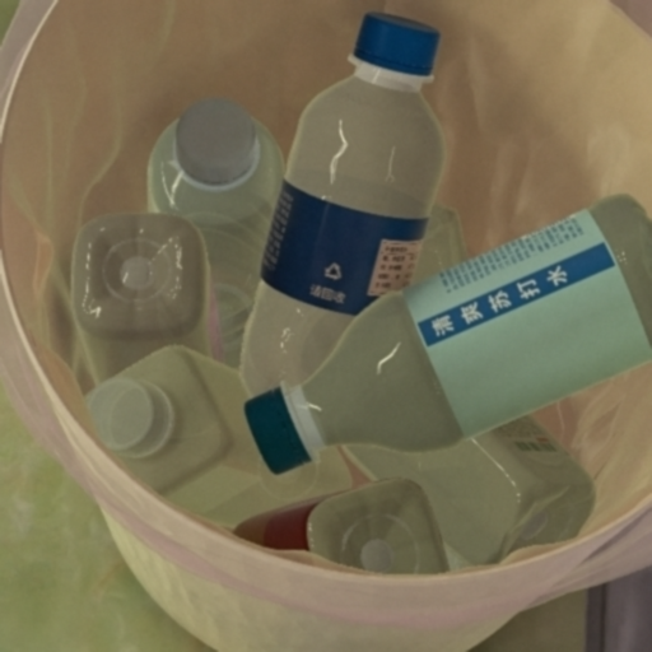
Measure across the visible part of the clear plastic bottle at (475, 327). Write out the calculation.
Actual size ~ 6.0 cm
Opposite edges: (449, 268), (515, 418)
Size in pixels = sqrt((515 - 449)**2 + (418 - 268)**2) = 164 px
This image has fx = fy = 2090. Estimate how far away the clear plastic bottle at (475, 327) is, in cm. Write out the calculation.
Distance = focal length * actual size / size in pixels = 2090 * 6.0 / 164 = 76.5 cm
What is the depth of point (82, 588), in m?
0.917
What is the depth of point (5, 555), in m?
0.920
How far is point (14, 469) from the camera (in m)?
0.932
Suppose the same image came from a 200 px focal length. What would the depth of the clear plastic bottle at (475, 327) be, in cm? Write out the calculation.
Distance = focal length * actual size / size in pixels = 200 * 6.0 / 164 = 7.3 cm
